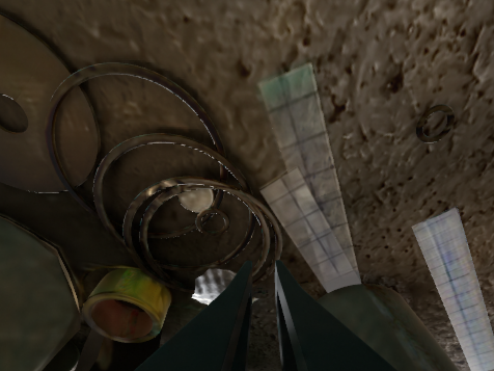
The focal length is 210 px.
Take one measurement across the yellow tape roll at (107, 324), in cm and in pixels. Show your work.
Physical size ~ 5.2 cm
Edges: (96, 286), (161, 328)
Size in the image = sqrt((161 - 96)**2 + (328 - 286)**2) = 77 px
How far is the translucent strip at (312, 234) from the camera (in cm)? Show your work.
Physical size ~ 2.6 cm
Edges: (296, 246), (328, 224)
Size in the image = sqrt((328 - 296)**2 + (246 - 224)**2) = 39 px
Depth = focal length * physical size / size in the image = 210 * 2.6 / 39 = 14.0 cm
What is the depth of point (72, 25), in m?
0.094
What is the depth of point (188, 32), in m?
0.095
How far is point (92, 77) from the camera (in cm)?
9.9
